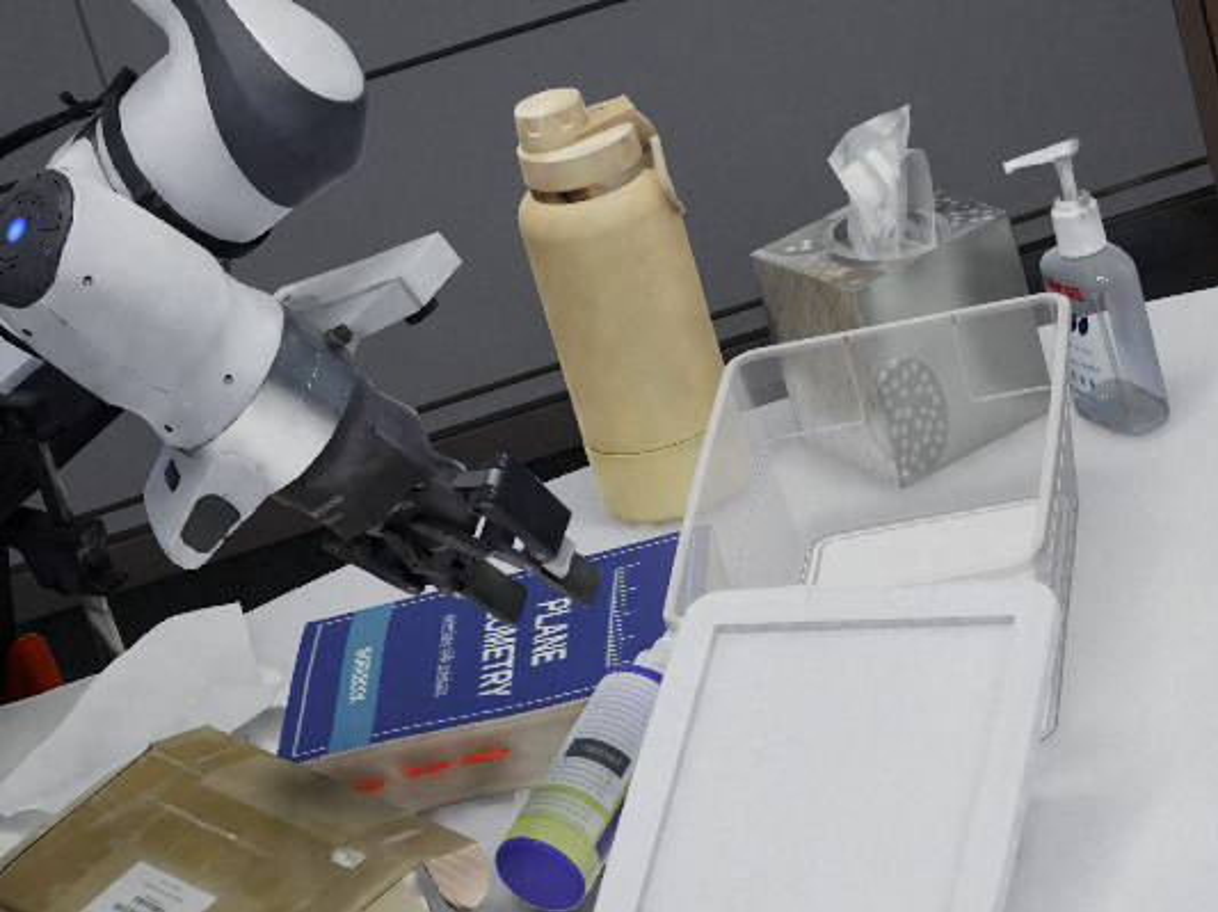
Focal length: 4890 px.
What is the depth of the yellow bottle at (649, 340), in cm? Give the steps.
Physical span ≈ 9.2 cm
Opposite edges: (562, 367), (712, 322)
Span in pixels = √((712 − 562)² + (367 − 322)²) = 157 px
Depth = focal length × physical span / span in pixels = 4890 × 9.2 / 157 = 286.5 cm
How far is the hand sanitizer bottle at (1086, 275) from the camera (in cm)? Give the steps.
Physical span ≈ 17.7 cm
Opposite edges: (1049, 147), (1135, 438)
Span in pixels = √((1135 − 1049)² + (438 − 147)²) = 303 px
Depth = focal length × physical span / span in pixels = 4890 × 17.7 / 303 = 285.7 cm
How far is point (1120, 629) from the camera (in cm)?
260.1
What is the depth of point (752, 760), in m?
2.39
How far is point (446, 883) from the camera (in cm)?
242.7
